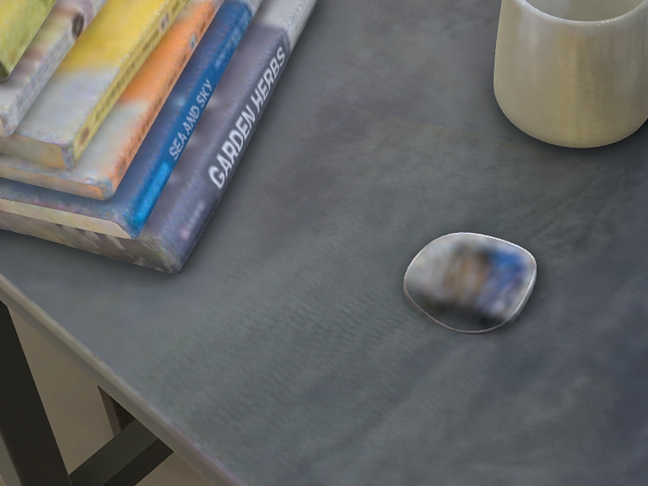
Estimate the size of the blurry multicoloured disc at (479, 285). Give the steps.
True size ≈ 6.3 cm
Edge pixels: (413, 259), (525, 304)
Size in the image = √((525 − 413)² + (304 − 259)²) = 121 px
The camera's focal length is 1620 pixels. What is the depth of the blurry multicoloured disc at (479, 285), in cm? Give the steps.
Depth = focal length × true size ÷ size in the image = 1620 × 6.3 ÷ 121 = 84.3 cm
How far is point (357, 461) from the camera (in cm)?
76.9
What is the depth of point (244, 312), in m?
0.833
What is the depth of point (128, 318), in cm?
83.6
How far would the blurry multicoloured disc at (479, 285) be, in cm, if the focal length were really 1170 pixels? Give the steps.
Depth = focal length × true size ÷ size in the image = 1170 × 6.3 ÷ 121 = 60.9 cm
